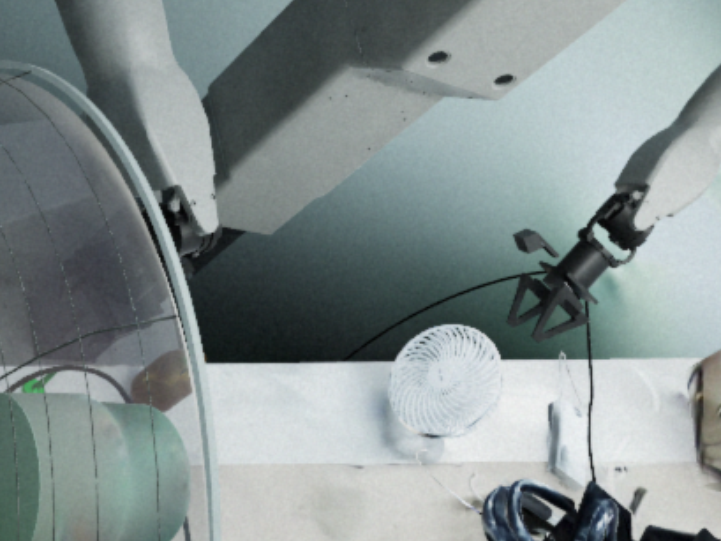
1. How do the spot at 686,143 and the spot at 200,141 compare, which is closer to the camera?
spot at 200,141
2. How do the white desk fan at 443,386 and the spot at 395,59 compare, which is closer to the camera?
spot at 395,59
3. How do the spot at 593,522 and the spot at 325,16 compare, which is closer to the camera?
spot at 325,16
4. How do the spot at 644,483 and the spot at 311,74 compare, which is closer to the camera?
spot at 311,74
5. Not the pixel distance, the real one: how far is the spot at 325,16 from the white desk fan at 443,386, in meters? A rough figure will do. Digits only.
0.5
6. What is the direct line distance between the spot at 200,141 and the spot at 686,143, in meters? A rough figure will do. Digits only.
0.8
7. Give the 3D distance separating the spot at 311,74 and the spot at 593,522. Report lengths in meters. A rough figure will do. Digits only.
0.8
